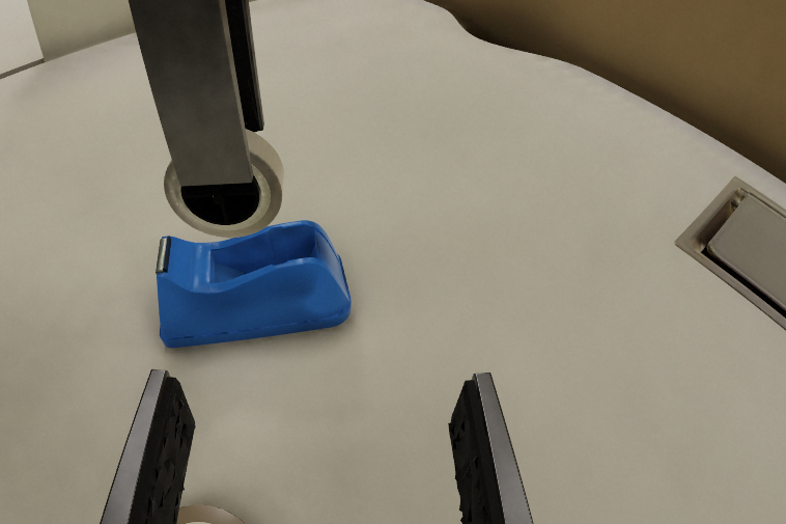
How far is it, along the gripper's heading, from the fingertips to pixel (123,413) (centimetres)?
5.5cm

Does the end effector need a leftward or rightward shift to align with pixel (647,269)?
right

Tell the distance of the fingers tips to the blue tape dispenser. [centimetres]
13.7cm

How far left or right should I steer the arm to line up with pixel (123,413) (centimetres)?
left 10.4cm

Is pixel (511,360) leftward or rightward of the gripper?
right

